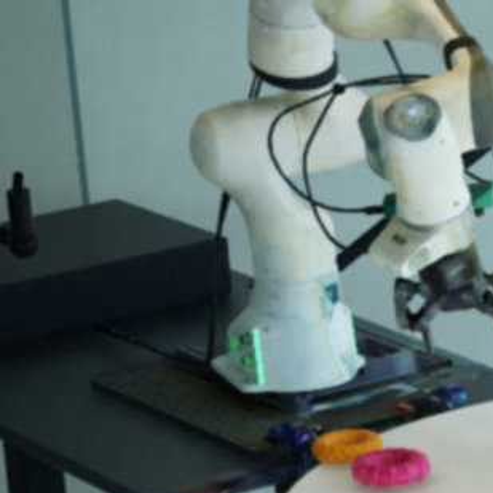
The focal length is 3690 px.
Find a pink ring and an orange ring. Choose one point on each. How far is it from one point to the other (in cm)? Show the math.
Pink ring: at (394, 469), depth ≈ 445.2 cm
Orange ring: at (351, 441), depth ≈ 461.5 cm
Difference in the image plane ≈ 6.6 cm
Depth difference = 461.5 − 445.2 = 16.3 cm
Straight-line distance = √(difference in the image plane² + depth difference²) = √(6.6² + 16.3²) = 17.6 cm
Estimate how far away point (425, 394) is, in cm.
494.8
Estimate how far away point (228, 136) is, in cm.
478.1
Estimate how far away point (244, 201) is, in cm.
483.2
